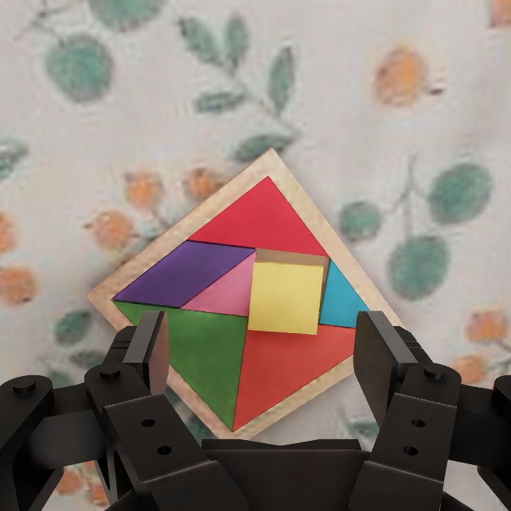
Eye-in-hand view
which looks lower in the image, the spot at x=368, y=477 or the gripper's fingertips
The spot at x=368, y=477 is lower in the image.

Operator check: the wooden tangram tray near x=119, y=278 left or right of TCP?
It's left for the wooden tangram tray near x=119, y=278.

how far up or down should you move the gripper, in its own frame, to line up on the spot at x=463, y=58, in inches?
Jog 3.4 inches up.

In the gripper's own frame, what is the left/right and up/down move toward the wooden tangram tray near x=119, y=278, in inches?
It's 2.6 inches left and 0.6 inches down in the gripper's frame.

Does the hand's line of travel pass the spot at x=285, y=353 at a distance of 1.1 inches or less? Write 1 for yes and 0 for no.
0

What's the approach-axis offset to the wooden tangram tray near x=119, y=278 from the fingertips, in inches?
About 4.1 inches, forward only.

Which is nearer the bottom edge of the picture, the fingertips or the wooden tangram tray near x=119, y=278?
The fingertips are nearer the bottom of the picture than the wooden tangram tray near x=119, y=278.

